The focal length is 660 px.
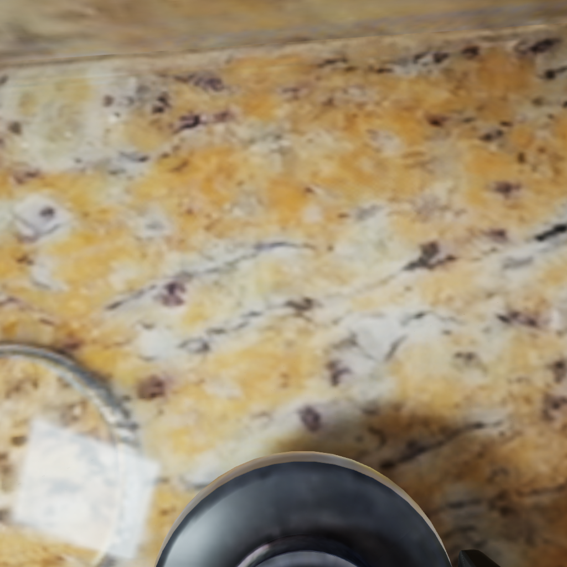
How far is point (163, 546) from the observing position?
0.340 feet

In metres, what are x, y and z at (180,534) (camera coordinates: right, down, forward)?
(-0.016, 0.038, 0.101)

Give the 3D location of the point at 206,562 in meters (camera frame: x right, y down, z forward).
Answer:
(-0.012, 0.042, 0.100)

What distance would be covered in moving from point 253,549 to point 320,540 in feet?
0.03

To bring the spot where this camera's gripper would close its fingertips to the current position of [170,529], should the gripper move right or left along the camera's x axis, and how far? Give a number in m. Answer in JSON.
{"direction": "left", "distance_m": 0.021}

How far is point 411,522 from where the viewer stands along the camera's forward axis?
101 millimetres

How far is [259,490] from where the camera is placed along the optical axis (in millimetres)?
101

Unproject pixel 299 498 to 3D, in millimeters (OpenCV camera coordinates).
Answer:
(2, 33, 101)

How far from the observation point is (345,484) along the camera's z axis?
10.2 centimetres

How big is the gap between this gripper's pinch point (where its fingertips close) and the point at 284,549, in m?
0.01

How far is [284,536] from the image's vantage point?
101 mm

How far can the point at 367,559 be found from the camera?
0.10 m

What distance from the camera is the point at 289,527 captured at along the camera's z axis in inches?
3.97

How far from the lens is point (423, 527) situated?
0.332 ft

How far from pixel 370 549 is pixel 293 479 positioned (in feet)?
0.05

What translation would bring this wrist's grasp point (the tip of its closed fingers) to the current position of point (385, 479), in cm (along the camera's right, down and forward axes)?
(1.3, -1.7, 0.2)

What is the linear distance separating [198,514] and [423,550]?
0.113 feet

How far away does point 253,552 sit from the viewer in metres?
0.10
